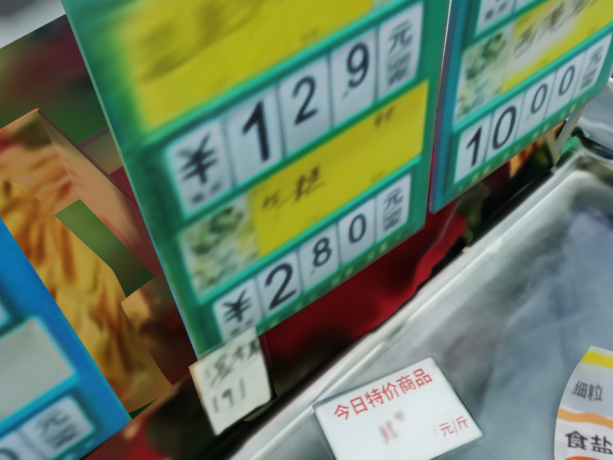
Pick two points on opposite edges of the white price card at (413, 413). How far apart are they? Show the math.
True span ≈ 13.8 cm
Opposite edges: (330, 447), (459, 396)
Span in pixels = √((459 − 330)² + (447 − 396)²) = 139 px
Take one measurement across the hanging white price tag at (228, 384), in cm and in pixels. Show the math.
True span ≈ 5.9 cm
Opposite edges: (201, 403), (266, 360)
Span in pixels = √((266 − 201)² + (403 − 360)²) = 78 px
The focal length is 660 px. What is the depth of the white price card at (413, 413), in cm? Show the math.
Distance from the camera = focal length × true span ÷ span in pixels = 660 × 13.8 ÷ 139 = 65.5 cm
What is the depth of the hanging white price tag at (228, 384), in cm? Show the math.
Distance from the camera = focal length × true span ÷ span in pixels = 660 × 5.9 ÷ 78 = 49.9 cm
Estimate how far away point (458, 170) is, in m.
0.531
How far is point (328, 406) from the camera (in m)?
0.661
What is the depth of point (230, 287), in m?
0.438
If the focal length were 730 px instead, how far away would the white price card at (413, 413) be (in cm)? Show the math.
Distance from the camera = focal length × true span ÷ span in pixels = 730 × 13.8 ÷ 139 = 72.5 cm
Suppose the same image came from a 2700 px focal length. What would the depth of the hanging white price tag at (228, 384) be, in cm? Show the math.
Distance from the camera = focal length × true span ÷ span in pixels = 2700 × 5.9 ÷ 78 = 204.2 cm
